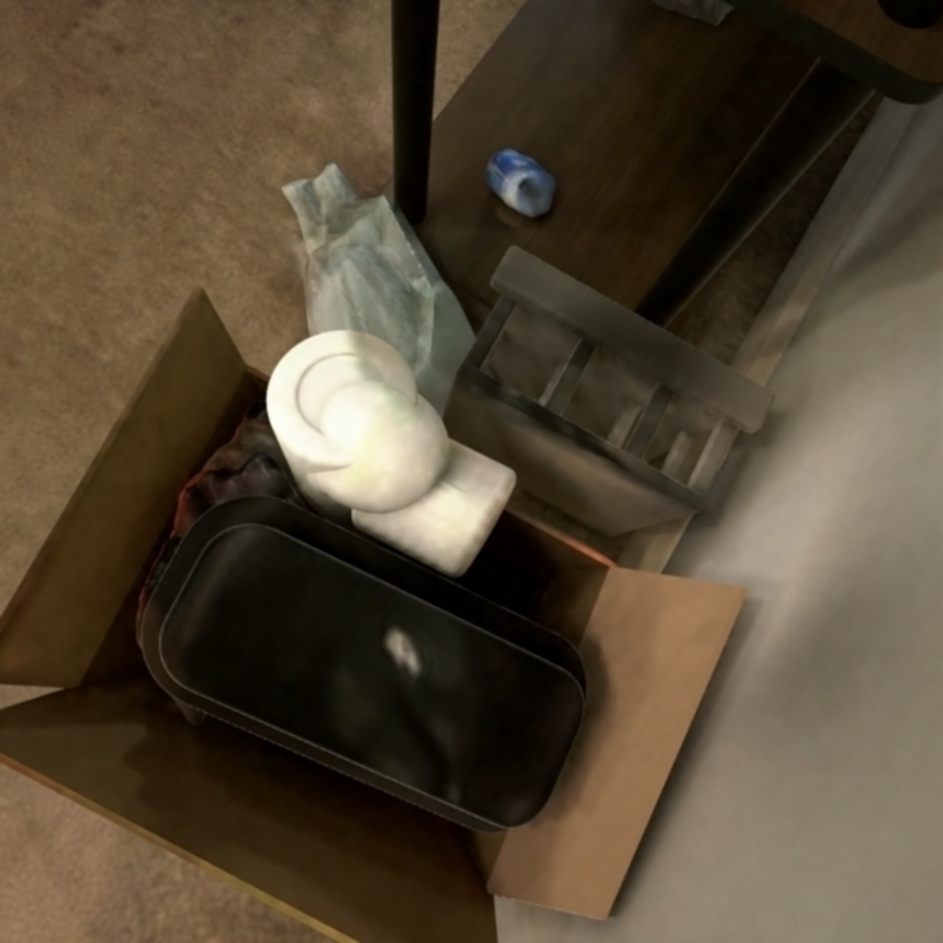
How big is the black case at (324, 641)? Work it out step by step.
Physical size ≈ 21.0 cm
Opposite edges: (164, 571), (570, 749)
Size in the image = sqrt((570 - 164)^2 + (749 - 571)^2) = 443 px
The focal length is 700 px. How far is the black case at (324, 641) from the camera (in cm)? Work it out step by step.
Distance = focal length * physical size / size in the image = 700 * 21.0 / 443 = 33.2 cm
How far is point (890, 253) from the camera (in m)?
0.486
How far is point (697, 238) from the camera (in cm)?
43.9
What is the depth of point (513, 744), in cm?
32.9
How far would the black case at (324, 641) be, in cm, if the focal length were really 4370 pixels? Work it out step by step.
Distance = focal length * physical size / size in the image = 4370 * 21.0 / 443 = 207.2 cm
